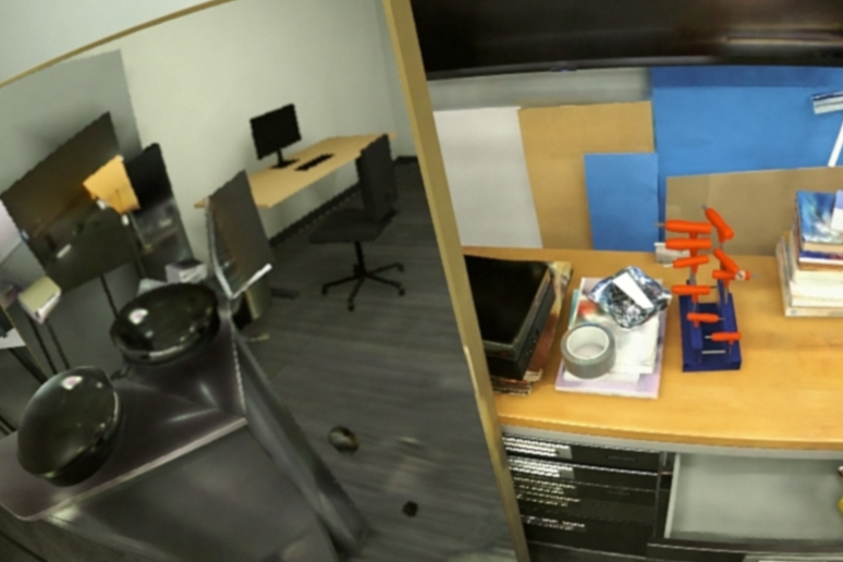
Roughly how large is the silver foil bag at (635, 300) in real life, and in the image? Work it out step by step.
Physical size ≈ 12.4 cm
Endpoints: (610, 276), (653, 317)
Size in pixels = √((653 - 610)² + (317 - 276)²) = 59 px
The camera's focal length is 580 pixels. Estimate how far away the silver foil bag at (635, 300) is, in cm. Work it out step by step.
Distance from the camera = focal length · physical size / size in pixels = 580 · 12.4 / 59 = 121.9 cm
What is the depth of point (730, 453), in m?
1.00
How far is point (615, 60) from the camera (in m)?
1.22
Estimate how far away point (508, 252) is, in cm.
151.7
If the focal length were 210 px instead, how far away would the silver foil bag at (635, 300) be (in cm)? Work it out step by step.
Distance from the camera = focal length · physical size / size in pixels = 210 · 12.4 / 59 = 44.1 cm
